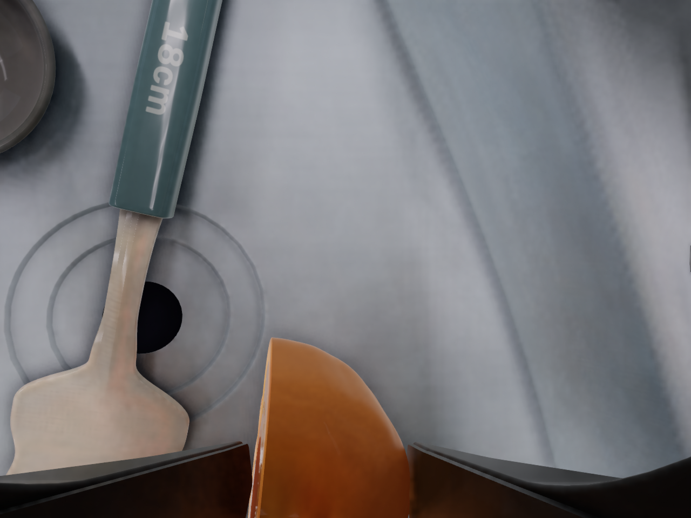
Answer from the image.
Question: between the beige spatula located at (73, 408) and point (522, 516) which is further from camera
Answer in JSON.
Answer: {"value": "beige spatula located at (73, 408)"}

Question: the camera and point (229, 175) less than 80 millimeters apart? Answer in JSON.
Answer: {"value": false}

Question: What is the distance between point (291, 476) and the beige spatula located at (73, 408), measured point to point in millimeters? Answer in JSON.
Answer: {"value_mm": 70}

